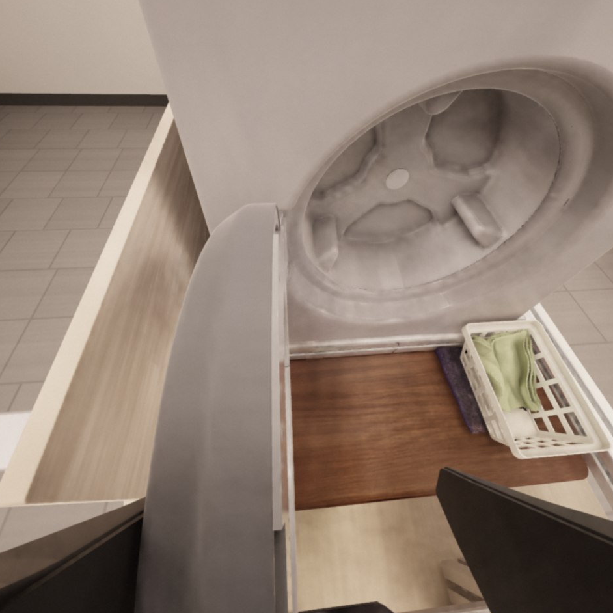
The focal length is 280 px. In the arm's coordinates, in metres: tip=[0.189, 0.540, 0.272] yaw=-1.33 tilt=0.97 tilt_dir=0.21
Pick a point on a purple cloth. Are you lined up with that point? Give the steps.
Purple cloth: at (464, 403)
Where the gripper would land, going straight down: (300, 488)
Offset right in the picture ≈ 0.208 m
Offset up in the picture ≈ 0.087 m
Picture right, in the arm's axes = (cos(yaw), sin(yaw)) = (cos(-1.33), sin(-1.33)) = (0.238, -0.971)
Picture up, in the arm's axes = (-sin(yaw), cos(yaw)) = (0.971, 0.238)
Move = offset right × picture right + offset up × picture up = 0.208 × (0.238, -0.971) + 0.087 × (0.971, 0.238) = (0.134, -0.181) m
Target = tip + move = (0.189, 0.540) + (0.134, -0.181) = (0.323, 0.359) m
Distance to move = √(0.134² + (-0.181)²) = 0.225 m
Lined up (within 0.02 m)? 0.225 ≥ 0.02, so no
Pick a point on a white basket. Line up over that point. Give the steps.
White basket: at (520, 420)
Where the gripper would land, going straight down: (300, 488)
Offset right in the picture ≈ 0.271 m
Offset up in the picture ≈ 0.066 m
Picture right, in the arm's axes = (cos(yaw), sin(yaw)) = (cos(-1.33), sin(-1.33)) = (0.238, -0.971)
Picture up, in the arm's axes = (-sin(yaw), cos(yaw)) = (0.971, 0.238)
Move = offset right × picture right + offset up × picture up = 0.271 × (0.238, -0.971) + 0.066 × (0.971, 0.238) = (0.129, -0.247) m
Target = tip + move = (0.189, 0.540) + (0.129, -0.247) = (0.318, 0.293) m
Distance to move = √(0.129² + (-0.247)²) = 0.279 m
Lined up before moving (within 0.02 m)? 0.279 ≥ 0.02, so no
